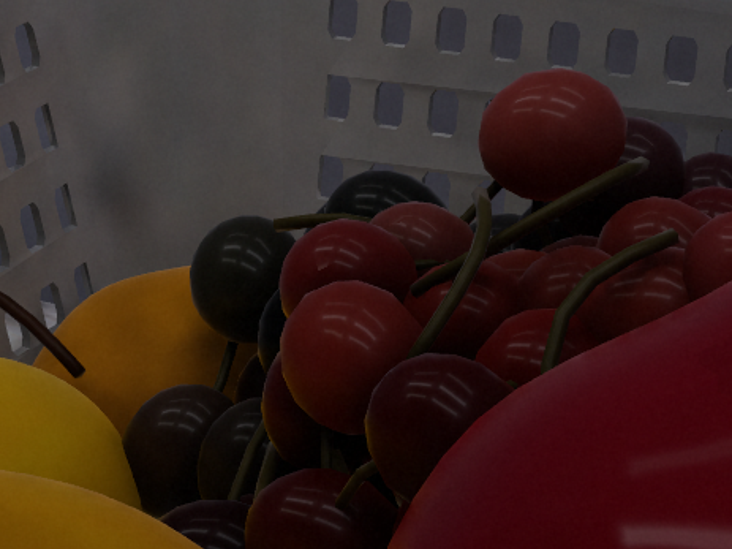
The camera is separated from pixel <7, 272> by 41.2 centimeters.
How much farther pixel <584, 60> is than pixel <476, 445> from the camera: 20.1 centimeters.
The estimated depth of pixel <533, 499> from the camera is 20.3 centimeters.
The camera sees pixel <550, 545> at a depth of 19.8 centimeters.
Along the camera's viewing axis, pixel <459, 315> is 30.3 centimeters out.
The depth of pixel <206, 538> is 29.8 centimeters.
